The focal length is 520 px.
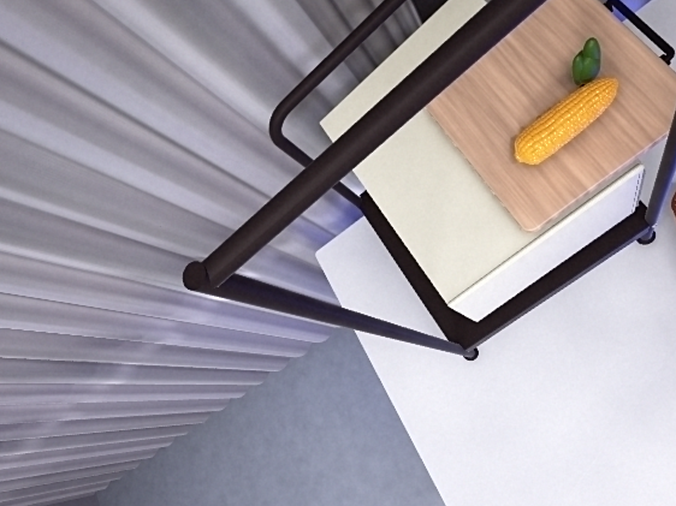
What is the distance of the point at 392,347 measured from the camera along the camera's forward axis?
1.064 meters

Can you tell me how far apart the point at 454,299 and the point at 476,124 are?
0.797 ft

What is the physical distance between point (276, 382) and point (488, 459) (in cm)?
123.9

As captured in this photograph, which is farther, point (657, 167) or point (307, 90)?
point (657, 167)

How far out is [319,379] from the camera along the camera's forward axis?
1.958m

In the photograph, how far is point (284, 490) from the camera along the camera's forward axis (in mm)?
1911

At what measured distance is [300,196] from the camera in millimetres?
298

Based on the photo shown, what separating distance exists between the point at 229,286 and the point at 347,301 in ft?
2.674

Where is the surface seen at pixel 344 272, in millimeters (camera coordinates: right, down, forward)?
(15, 48, 1156)

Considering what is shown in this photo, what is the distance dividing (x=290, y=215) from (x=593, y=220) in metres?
0.567

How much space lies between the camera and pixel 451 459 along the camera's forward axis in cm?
95.7

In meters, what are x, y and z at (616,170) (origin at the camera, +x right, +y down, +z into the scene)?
(0.339, -0.096, 0.655)

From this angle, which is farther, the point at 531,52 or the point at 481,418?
the point at 481,418

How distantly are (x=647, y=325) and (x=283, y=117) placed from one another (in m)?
0.686

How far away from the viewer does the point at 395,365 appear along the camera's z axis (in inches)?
41.44

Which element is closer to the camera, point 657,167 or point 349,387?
point 657,167

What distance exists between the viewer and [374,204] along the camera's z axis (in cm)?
103.1

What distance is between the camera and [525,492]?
2.911 feet

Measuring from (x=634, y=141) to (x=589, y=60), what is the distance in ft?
0.358

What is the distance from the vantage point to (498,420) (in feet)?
3.079

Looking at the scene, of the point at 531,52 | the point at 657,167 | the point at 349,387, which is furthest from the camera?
the point at 349,387

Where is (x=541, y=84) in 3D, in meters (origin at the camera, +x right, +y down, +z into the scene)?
(0.267, -0.214, 0.722)

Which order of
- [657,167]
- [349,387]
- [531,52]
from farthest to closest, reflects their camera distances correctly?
[349,387], [657,167], [531,52]
